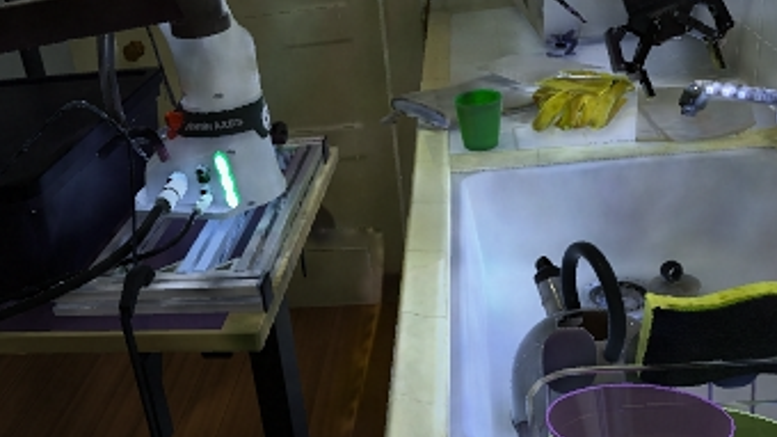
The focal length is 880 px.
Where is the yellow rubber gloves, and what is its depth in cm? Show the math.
Position in the image: (551, 99)
Edges: (535, 101), (626, 101)
Apparent size = 626 - 535 = 91 px
Physical size ≈ 15.1 cm
Distance = focal length × physical size / apparent size = 880 × 15.1 / 91 = 146.0 cm
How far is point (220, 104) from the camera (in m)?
1.158
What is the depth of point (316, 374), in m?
2.569
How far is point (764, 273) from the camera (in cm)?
127.9
